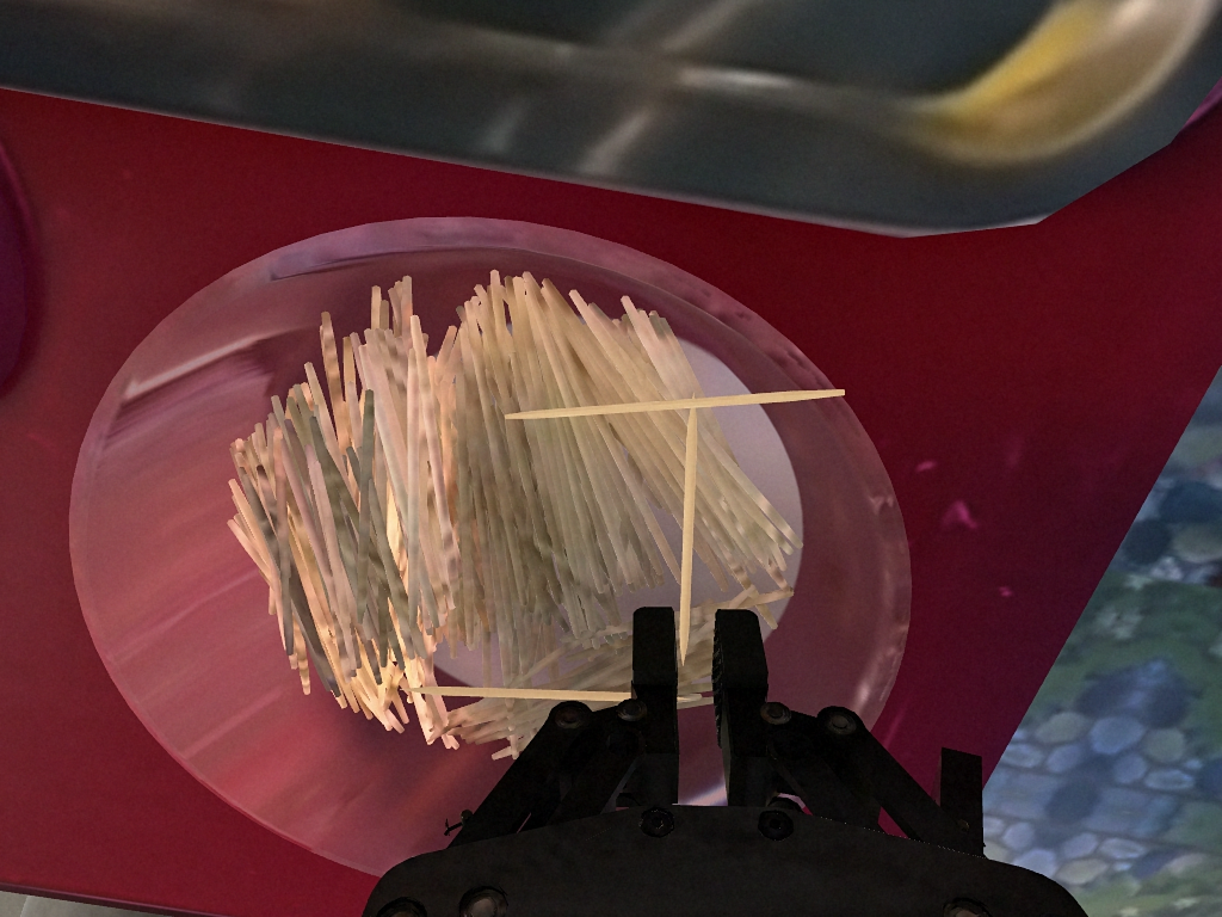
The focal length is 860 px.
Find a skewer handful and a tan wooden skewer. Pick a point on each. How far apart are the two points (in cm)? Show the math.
Skewer handful: at (567, 541), depth ≈ 17.4 cm
Tan wooden skewer: at (684, 616), depth ≈ 17.9 cm
Difference in the image plane ≈ 2.9 cm
Depth difference = 17.9 - 17.4 = 0.5 cm
Total distance = sqrt(difference in the image plane^2 + depth difference^2) = sqrt(2.9^2 + 0.5^2) = 2.9 cm
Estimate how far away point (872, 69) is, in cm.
13.9
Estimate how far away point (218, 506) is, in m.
0.174
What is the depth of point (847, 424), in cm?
13.2
